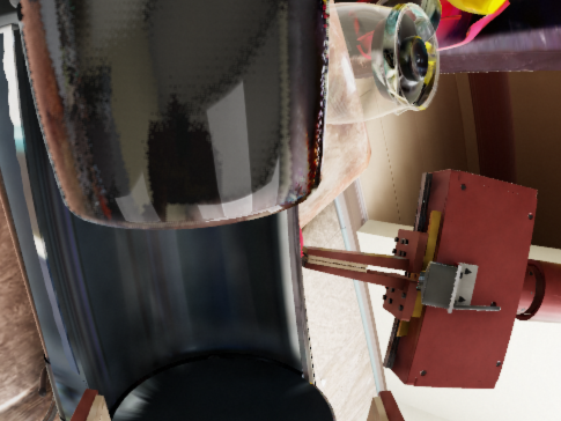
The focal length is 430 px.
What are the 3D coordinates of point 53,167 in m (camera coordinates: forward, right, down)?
(0.141, -0.082, -0.015)

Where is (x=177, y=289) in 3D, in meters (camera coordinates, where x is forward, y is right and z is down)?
(0.276, -0.067, 0.053)

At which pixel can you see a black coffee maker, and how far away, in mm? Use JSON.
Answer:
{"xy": [215, 140], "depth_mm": 121}

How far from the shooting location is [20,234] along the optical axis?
0.621ft

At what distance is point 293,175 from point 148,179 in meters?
0.05

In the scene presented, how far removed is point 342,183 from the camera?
518 millimetres

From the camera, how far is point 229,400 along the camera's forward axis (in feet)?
0.82

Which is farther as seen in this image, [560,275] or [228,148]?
[560,275]

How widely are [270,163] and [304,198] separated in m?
0.03

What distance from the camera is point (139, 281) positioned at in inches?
10.17

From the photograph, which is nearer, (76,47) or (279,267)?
(76,47)

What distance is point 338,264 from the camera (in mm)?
264

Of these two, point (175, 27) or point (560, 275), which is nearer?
point (175, 27)

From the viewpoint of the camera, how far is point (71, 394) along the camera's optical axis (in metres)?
0.21

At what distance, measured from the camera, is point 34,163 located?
0.17 metres

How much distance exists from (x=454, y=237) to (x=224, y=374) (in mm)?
173

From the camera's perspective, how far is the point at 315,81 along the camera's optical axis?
0.14 meters

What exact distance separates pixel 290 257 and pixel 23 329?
0.20m
